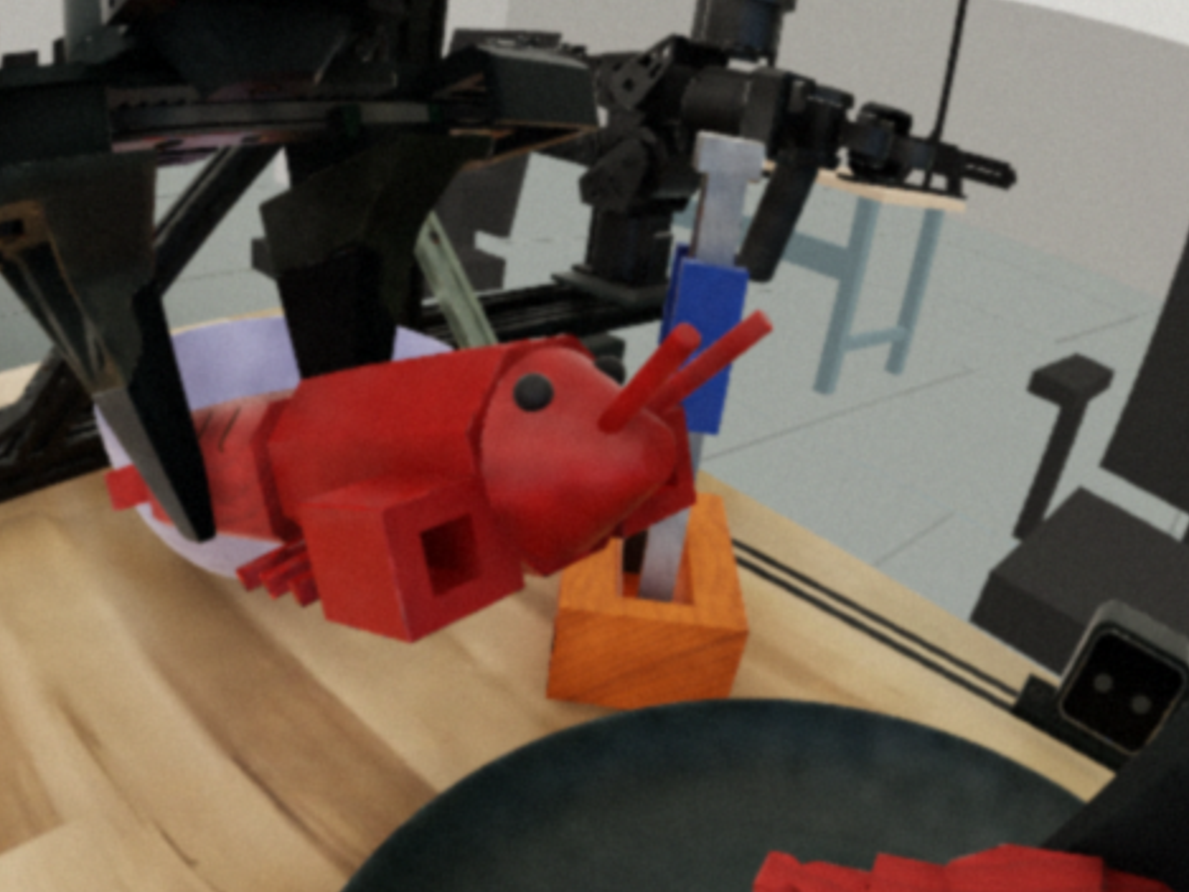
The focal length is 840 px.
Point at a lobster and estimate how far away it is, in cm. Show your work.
Location: (461, 479)
Edge pixels: (487, 346), (525, 574)
Size in pixels = √((525 - 487)² + (574 - 346)²) = 231 px
Real size ≈ 2.9 cm
Distance from the camera = focal length · real size / size in pixels = 840 · 2.9 / 231 = 10.5 cm
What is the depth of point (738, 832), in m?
0.233
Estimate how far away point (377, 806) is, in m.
0.234
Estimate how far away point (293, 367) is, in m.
0.374
